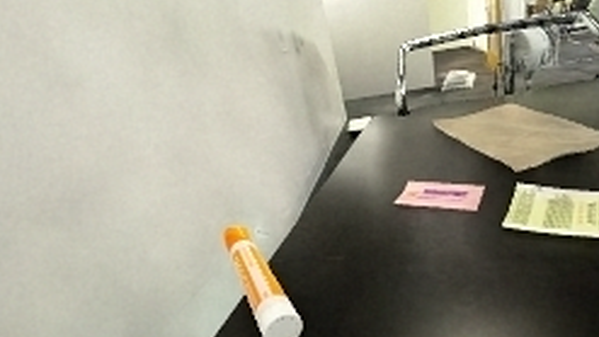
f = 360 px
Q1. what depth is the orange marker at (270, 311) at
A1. 17.1 centimeters or so.

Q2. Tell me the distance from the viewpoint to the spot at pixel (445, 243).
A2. I'd estimate 20.3 centimeters.

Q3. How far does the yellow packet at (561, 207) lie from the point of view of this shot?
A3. 19.1 centimeters.

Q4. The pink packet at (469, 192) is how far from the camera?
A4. About 24.5 centimeters from the camera.

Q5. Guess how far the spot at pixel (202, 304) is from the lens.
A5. It's about 126.0 centimeters away.

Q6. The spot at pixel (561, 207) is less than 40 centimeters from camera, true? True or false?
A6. true

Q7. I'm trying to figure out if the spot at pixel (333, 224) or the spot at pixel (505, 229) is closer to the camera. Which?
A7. It's the spot at pixel (505, 229).

